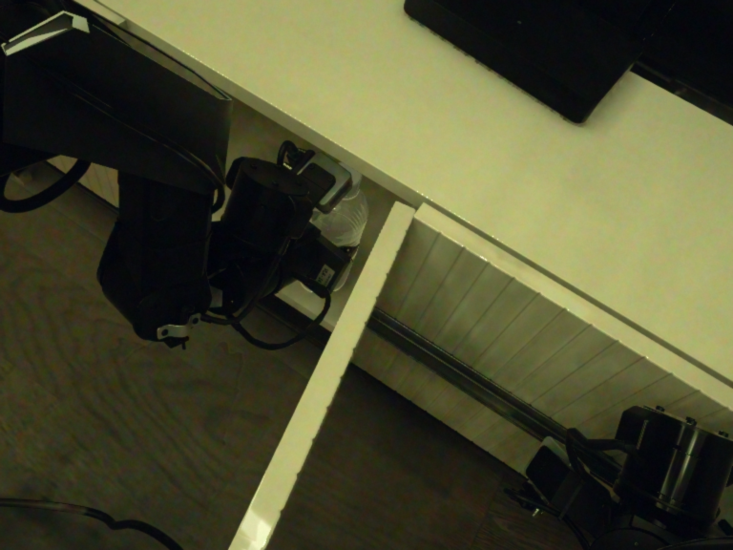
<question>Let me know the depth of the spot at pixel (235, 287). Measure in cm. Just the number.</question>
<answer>44.7</answer>
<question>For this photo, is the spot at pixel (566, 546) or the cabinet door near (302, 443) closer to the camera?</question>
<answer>cabinet door near (302, 443)</answer>
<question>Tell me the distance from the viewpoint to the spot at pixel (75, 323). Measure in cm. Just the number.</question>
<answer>77.8</answer>
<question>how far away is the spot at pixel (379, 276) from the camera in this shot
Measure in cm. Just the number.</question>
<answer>39.2</answer>
